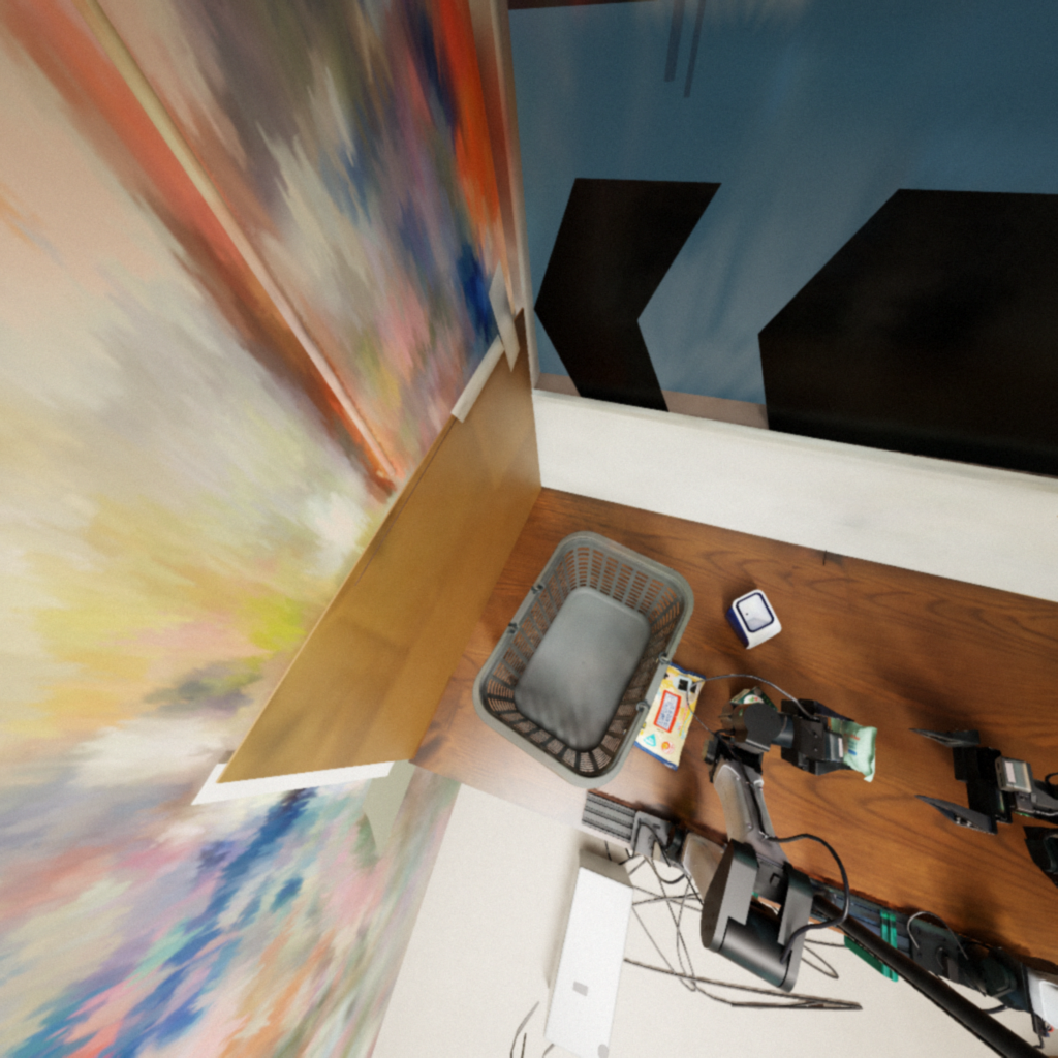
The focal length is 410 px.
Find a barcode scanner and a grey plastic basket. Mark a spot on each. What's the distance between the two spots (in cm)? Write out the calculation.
Barcode scanner: at (757, 611), depth ≈ 101.0 cm
Grey plastic basket: at (589, 672), depth ≈ 100.9 cm
Offset in the image plane ≈ 43.8 cm
Depth offset = 101.0 - 100.9 = 0.1 cm
Straight-line distance = √(offset in the image plane² + depth offset²) = √(43.8² + 0.1²) = 43.8 cm
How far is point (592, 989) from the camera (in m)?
1.132
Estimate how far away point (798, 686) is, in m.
0.973
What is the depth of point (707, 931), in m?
0.505
